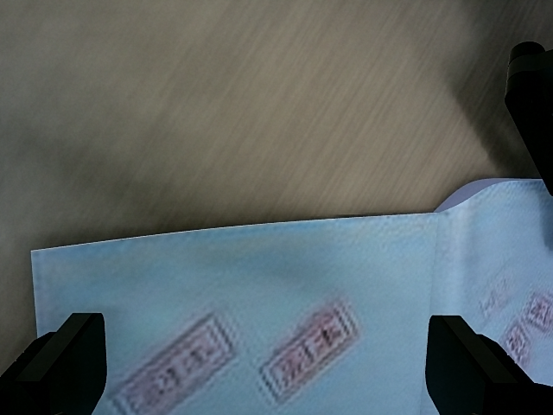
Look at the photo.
how much sideways and how much vertical for the gripper to target the surface at <340, 249>
Measure in cm. No need to be exact.
Answer:
right: 3 and up: 1
Approach-axis distance from fingertips to the surface at <340, 249>, please. Measure in cm. No need to be exact. Just the number.
Answer:
5
Relative to my gripper, is the surface at <537, 328> on the left or the right?
Answer:
right
Distance and direction, both horizontal and vertical, from the gripper's aim to the surface at <469, 184>? Measure in cm. No need to be exact.
Answer:
right: 8 and up: 3
How far does the hand have to reach forward to get level with the surface at <537, 328>? Measure in cm. No need to be exact. Just the number.
Answer:
10
Would the hand remain short of the surface at <469, 184> following a 20 centimetres forward move along its axis? (Y/N)
Answer:
N
